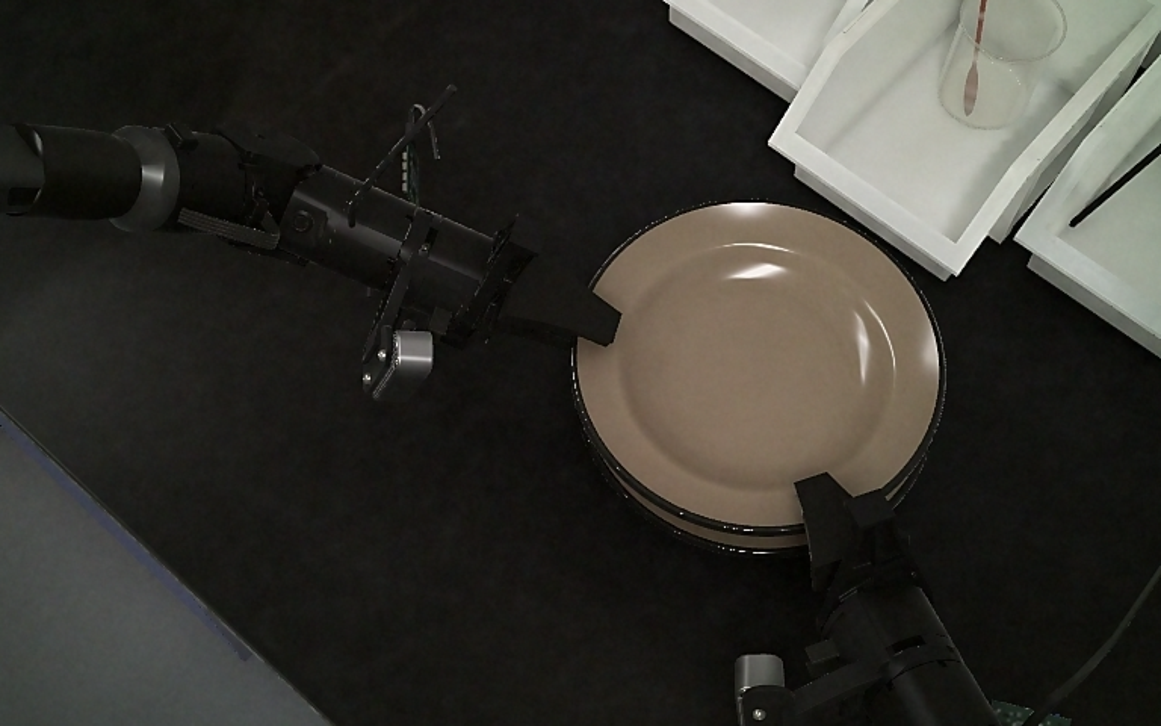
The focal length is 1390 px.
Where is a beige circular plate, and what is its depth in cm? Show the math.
Position in the image: (702, 380)
Endpoints: (591, 440), (920, 291)
Size in pixels = √((920 − 591)² + (440 − 291)²) = 361 px
True size ≈ 22.9 cm
Depth = focal length × true size ÷ size in pixels = 1390 × 22.9 ÷ 361 = 88.2 cm
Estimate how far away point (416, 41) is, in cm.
107.2
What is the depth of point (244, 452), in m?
0.91
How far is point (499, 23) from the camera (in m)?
1.08
